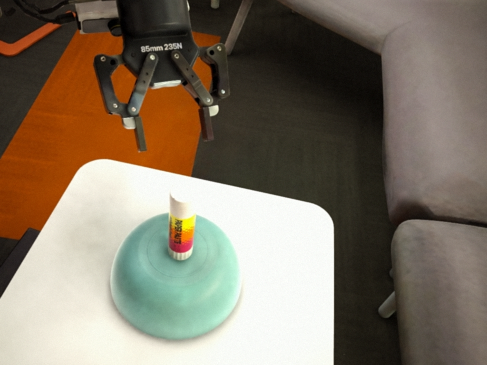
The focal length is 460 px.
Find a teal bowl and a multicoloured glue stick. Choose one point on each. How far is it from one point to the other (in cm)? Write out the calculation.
Teal bowl: pixel (201, 283), depth ≈ 54.2 cm
Multicoloured glue stick: pixel (180, 239), depth ≈ 52.0 cm
Difference across the image ≈ 5.8 cm
Depth difference = 54.2 - 52.0 = 2.2 cm
Total distance = √(difference across the image² + depth difference²) = √(5.8² + 2.2²) = 6.2 cm
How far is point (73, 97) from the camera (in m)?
1.727
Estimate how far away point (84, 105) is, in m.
1.707
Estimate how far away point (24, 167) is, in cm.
148.4
